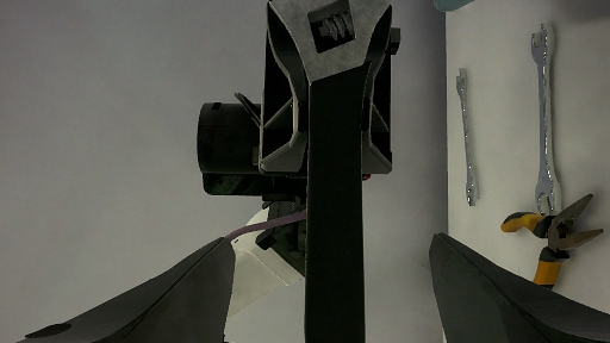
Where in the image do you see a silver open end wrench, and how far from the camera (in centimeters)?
(542,186), 39.1 centimeters

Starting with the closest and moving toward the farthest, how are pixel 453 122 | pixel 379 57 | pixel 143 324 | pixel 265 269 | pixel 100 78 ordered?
pixel 143 324 → pixel 379 57 → pixel 265 269 → pixel 453 122 → pixel 100 78

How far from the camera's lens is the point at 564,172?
371mm

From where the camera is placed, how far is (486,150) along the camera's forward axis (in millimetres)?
549

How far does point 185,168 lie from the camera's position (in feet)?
2.59

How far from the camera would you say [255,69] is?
0.75 meters

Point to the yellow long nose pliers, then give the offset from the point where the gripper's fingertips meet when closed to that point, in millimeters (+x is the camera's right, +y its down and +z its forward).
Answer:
(524, 219), offset (192, 24, 268)

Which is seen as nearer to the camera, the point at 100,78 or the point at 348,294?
the point at 348,294

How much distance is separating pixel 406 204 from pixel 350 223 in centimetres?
61.9

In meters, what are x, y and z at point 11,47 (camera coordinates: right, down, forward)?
(-0.487, -0.206, 0.762)

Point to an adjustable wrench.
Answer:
(335, 100)

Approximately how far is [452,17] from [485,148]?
0.22 m

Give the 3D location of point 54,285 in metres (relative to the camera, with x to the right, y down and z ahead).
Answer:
(-0.460, 0.209, 0.843)

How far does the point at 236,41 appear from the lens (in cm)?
74.3

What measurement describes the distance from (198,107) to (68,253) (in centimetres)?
36.0

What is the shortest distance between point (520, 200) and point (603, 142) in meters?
0.15

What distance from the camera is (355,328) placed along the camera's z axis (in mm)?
190

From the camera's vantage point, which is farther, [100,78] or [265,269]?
[100,78]

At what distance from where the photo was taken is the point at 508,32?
46.5cm

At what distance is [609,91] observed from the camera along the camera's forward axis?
30.5 cm
